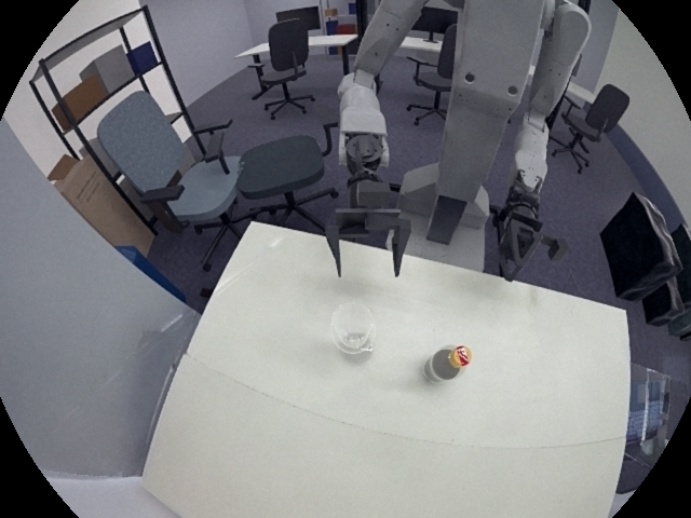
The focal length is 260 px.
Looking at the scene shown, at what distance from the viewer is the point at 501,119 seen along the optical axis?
59.0 cm

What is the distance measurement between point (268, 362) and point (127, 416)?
15.87 inches

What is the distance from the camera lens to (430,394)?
1.400ft

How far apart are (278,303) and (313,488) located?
40.1cm

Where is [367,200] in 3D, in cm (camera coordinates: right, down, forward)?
(2.9, -7.8, 33.1)

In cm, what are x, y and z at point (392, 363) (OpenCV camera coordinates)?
(9.2, 20.4, 46.8)

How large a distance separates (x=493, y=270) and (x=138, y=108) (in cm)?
223.5

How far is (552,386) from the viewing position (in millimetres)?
388

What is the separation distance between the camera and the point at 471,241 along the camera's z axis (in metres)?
1.193

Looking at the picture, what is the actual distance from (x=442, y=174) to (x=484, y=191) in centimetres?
53.8

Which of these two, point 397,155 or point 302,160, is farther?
point 397,155

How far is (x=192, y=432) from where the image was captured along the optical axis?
39.5 centimetres

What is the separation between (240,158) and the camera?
4.407 feet

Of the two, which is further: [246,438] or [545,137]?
[545,137]

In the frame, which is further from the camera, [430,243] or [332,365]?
[430,243]

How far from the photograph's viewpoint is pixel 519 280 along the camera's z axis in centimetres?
132.4

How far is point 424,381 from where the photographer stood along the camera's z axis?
0.442m
